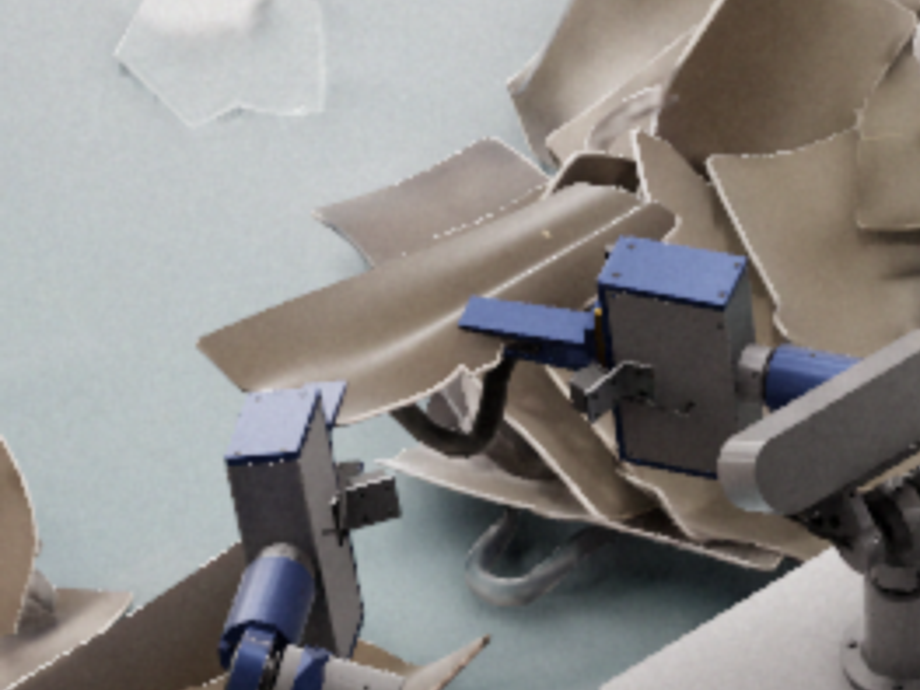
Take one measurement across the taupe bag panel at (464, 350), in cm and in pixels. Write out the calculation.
Actual size ~ 13.0 cm
Opposite edges: (423, 249), (499, 434)
Size in the image = sqrt((499 - 423)**2 + (434 - 249)**2) = 200 px
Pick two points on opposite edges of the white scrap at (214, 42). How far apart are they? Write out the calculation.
Actual size ~ 14.7 cm
Opposite edges: (116, 55), (321, 28)
Size in the image = sqrt((321 - 116)**2 + (55 - 28)**2) = 207 px
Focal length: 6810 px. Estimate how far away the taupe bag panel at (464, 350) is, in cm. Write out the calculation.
Depth = focal length * actual size / size in the image = 6810 * 13.0 / 200 = 442.6 cm
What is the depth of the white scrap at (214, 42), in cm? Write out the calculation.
Depth = focal length * actual size / size in the image = 6810 * 14.7 / 207 = 483.6 cm
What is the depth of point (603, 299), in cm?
413.9
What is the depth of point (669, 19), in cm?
478.6
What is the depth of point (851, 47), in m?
4.713
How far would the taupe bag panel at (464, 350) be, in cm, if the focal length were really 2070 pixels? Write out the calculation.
Depth = focal length * actual size / size in the image = 2070 * 13.0 / 200 = 134.6 cm
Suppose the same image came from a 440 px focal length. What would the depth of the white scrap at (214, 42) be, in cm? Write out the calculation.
Depth = focal length * actual size / size in the image = 440 * 14.7 / 207 = 31.2 cm
